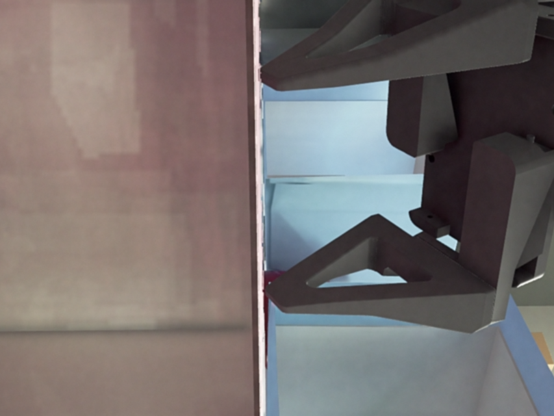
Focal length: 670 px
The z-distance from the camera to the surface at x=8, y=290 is 10.4 inches.
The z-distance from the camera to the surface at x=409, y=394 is 19.3 inches.
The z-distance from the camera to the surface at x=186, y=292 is 10.5 inches.
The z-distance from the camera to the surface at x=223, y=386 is 9.4 inches.
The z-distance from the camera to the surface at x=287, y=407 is 19.5 inches.
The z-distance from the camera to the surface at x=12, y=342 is 10.4 inches.
